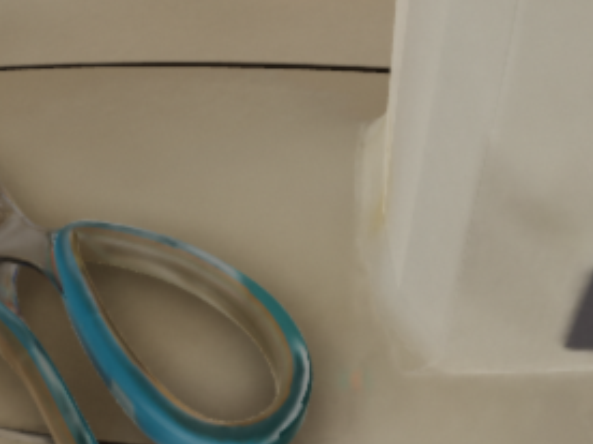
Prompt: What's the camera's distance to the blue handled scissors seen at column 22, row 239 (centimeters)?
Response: ~20 cm

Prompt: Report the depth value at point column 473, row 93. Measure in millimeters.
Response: ~122 mm

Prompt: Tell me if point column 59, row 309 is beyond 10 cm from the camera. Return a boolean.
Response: true

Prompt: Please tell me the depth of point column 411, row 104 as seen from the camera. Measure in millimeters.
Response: ~157 mm

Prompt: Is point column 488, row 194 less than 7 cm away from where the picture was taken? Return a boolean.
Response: false

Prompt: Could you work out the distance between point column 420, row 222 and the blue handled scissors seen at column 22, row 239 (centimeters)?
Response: ~12 cm

